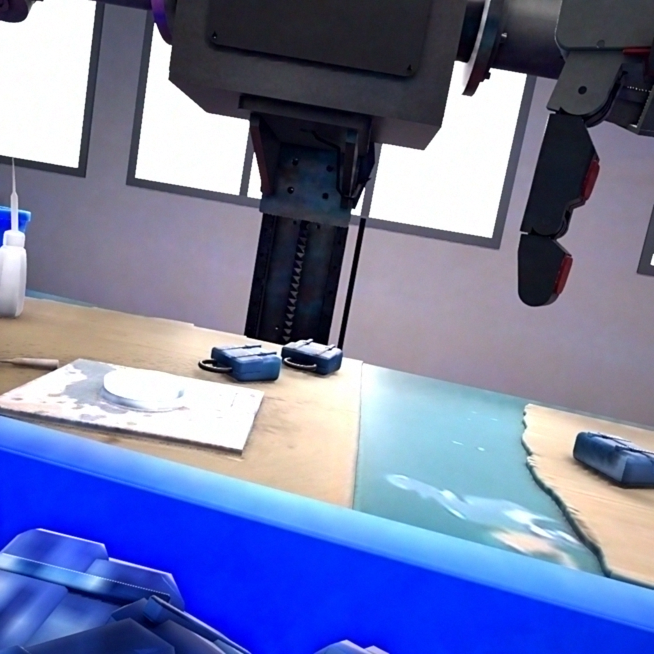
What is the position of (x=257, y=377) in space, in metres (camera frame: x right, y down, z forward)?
(-0.047, 0.034, 0.402)

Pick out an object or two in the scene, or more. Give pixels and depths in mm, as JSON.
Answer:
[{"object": "white square card", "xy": [56, 391], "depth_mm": 305}, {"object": "white round cap", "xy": [159, 396], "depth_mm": 306}]

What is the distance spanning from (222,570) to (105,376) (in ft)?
0.725

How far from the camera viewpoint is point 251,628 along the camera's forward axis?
120 millimetres

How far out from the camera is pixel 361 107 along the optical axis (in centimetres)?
66.9

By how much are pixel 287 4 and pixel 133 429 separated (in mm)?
556

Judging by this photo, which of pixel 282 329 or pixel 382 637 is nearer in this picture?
pixel 382 637

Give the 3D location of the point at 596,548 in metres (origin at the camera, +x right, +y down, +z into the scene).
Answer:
(0.111, 0.091, 0.245)

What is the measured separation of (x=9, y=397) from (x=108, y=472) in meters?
0.192

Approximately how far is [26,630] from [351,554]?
5.6 cm

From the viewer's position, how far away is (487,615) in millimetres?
110

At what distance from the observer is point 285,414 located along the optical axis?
0.349 meters

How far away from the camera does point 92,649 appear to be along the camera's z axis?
80mm

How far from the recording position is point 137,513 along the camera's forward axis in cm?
12.3

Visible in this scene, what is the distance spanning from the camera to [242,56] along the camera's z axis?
667 millimetres

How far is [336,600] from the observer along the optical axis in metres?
0.116

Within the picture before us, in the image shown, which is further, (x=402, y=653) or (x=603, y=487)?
(x=603, y=487)

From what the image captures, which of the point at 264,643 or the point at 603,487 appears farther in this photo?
the point at 603,487
